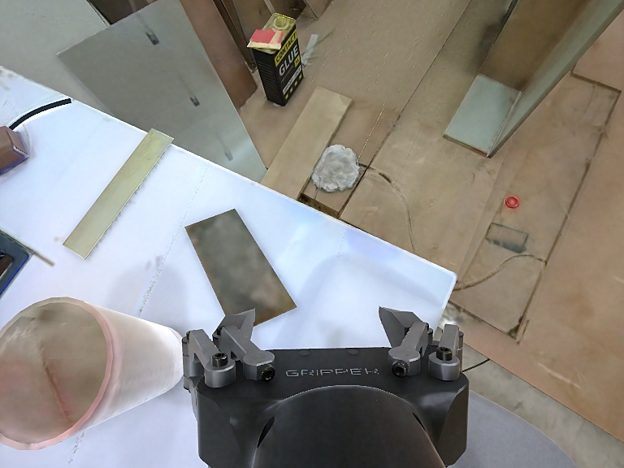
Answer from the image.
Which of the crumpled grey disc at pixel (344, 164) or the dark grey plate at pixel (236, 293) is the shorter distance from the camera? The dark grey plate
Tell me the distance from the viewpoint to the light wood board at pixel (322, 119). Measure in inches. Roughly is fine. Approximately 48 in
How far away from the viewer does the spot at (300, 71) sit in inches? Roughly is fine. Approximately 50 in
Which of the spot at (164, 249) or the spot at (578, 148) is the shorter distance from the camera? The spot at (164, 249)
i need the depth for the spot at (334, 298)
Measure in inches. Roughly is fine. Approximately 11 in
